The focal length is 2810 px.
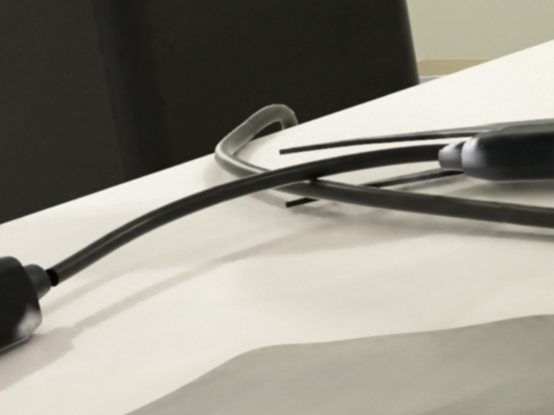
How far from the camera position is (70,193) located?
1.055 m

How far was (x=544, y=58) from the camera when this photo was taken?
68.8 cm

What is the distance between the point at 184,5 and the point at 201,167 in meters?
0.395

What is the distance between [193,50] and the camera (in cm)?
102.0

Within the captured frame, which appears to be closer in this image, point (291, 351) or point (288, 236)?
point (291, 351)

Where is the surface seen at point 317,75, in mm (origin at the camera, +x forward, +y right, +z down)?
(1055, 15, -50)

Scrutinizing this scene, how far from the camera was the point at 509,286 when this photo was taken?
47.2 cm

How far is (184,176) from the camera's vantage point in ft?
2.031

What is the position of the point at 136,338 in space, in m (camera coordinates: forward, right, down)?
(0.482, -0.024, 0.023)

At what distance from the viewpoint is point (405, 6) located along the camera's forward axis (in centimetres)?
108.1

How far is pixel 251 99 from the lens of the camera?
3.402 ft

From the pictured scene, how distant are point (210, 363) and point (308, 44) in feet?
1.970

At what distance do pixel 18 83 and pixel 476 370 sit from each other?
2.199 feet

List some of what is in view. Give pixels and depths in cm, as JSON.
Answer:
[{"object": "long black cord", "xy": [391, 198], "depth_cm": 53.2}, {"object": "black cable", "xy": [504, 161], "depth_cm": 54.1}]

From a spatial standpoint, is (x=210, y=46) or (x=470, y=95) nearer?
(x=470, y=95)

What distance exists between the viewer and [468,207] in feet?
1.693

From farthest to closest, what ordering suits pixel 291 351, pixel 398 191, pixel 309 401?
pixel 398 191 > pixel 291 351 > pixel 309 401

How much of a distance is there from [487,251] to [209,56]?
1.745ft
